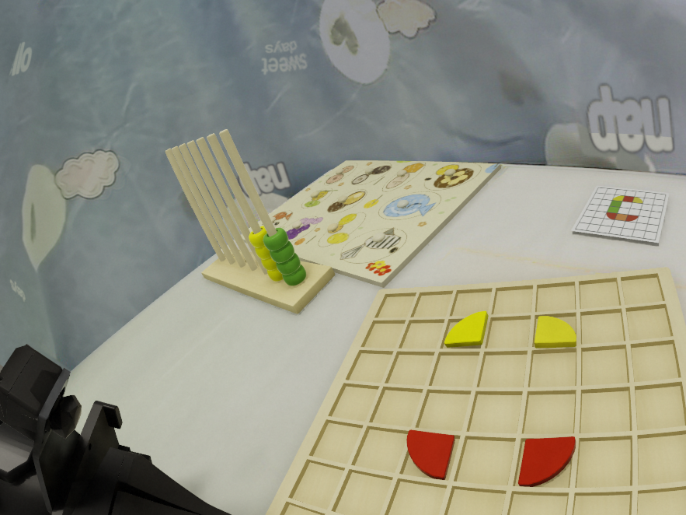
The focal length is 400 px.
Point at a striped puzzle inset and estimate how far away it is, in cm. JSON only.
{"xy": [389, 244], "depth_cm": 38.2}
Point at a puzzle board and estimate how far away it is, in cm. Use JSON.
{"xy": [427, 223], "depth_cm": 39.0}
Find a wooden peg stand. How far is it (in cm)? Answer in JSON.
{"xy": [251, 283], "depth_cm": 40.3}
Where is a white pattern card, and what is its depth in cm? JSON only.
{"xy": [638, 207], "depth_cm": 29.4}
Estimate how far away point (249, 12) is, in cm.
53.3
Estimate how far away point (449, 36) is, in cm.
39.6
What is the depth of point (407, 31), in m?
0.434
